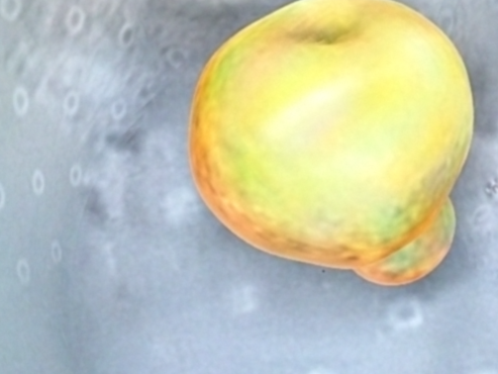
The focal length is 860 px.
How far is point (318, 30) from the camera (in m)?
0.207
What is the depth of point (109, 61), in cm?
23.9
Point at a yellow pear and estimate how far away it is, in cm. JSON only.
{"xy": [364, 191], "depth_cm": 20.2}
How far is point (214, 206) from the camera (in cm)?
21.9
